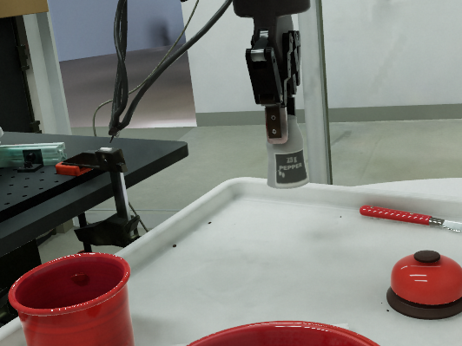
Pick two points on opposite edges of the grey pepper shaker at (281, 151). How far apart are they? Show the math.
Actual size ≈ 3.7 cm
Edge pixels: (267, 152), (303, 151)
Size in the image = √((303 - 267)² + (152 - 151)²) = 36 px
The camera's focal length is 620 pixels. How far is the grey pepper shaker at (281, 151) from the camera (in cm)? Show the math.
Distance from the camera = focal length · actual size / size in the image = 620 · 3.7 / 36 = 63.7 cm
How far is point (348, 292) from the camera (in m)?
0.579
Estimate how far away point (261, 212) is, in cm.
79.0
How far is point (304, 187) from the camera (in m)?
0.796
